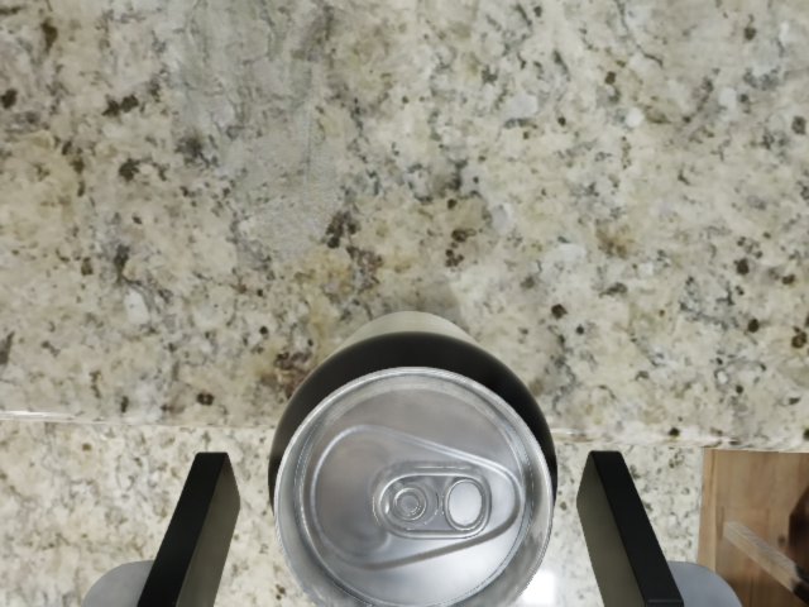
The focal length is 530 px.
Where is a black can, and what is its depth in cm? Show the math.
Pixel: (386, 424)
Endpoints: (269, 459), (555, 459)
Span in the image = 555 − 269 = 286 px
True span ≈ 6.1 cm
Depth = focal length × true span / span in the image = 530 × 6.1 / 286 = 11.3 cm
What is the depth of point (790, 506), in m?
1.211
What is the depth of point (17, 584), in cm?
34.9
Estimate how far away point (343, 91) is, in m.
0.223
